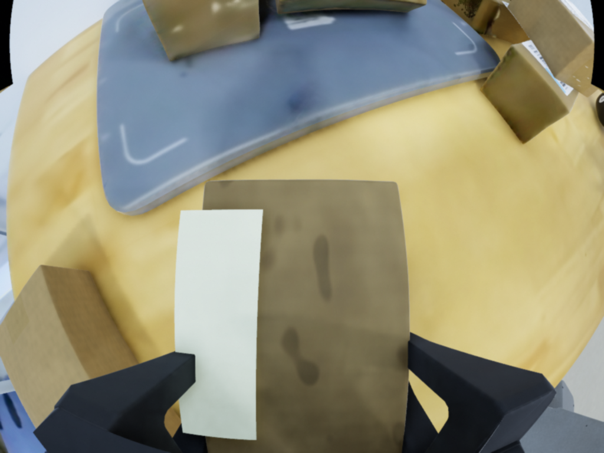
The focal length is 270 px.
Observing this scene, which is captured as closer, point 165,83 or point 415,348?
point 415,348

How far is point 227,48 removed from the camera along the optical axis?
0.751 ft

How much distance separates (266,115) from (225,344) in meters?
0.19

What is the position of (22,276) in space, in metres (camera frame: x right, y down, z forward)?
(-0.339, 0.061, 0.189)

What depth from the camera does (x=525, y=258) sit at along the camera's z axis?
0.662ft

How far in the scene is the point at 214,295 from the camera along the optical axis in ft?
0.25

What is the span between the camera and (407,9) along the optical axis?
235mm

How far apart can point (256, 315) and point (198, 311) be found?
0.02 metres

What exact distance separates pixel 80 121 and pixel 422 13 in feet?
1.54

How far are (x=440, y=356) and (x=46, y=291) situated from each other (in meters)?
0.24

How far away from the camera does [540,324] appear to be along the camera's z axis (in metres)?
0.19

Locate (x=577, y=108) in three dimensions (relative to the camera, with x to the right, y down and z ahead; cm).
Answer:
(50.5, -21.5, 26.0)

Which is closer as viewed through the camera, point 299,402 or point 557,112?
point 299,402

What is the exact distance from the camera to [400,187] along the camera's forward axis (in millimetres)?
215

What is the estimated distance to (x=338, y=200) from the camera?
0.09 m

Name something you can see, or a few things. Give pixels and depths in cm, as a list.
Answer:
- brown parcel (273, 355): 7.5 cm

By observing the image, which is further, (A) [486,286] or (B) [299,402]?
(A) [486,286]

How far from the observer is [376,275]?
0.08 metres
